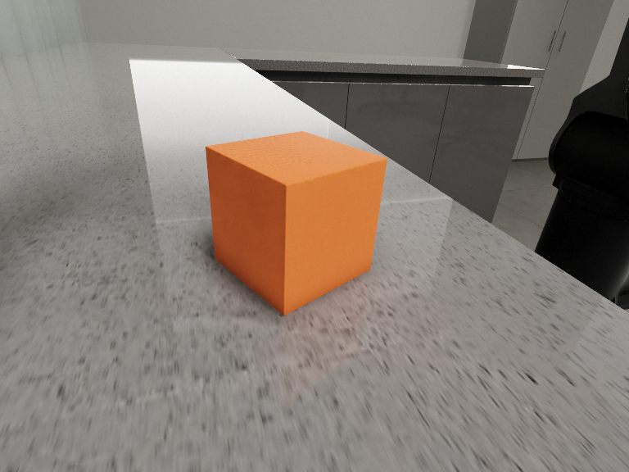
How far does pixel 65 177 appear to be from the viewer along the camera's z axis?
11.23 inches

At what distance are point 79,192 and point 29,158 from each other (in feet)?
0.335

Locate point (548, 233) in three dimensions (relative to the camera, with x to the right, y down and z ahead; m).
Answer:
(0.209, -0.002, 0.334)

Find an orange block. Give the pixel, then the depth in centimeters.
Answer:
[290, 223], 14.1 centimeters

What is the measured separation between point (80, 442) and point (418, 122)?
1835 millimetres

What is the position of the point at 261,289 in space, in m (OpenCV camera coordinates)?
(-0.024, 0.024, 0.168)

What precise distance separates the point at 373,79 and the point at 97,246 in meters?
1.620

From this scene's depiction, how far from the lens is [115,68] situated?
0.910 metres

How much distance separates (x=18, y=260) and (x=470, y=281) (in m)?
0.228

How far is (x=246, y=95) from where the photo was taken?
2.178ft

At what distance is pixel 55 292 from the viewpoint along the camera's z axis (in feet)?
0.547

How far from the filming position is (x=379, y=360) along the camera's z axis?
14.3 cm

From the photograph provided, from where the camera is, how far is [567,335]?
0.526ft

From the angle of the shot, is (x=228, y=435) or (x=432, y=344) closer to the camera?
(x=228, y=435)

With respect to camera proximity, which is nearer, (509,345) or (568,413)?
(568,413)

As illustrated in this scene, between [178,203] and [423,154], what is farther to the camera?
[423,154]

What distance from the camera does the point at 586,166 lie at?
299mm

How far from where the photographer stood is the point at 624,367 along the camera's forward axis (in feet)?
0.479
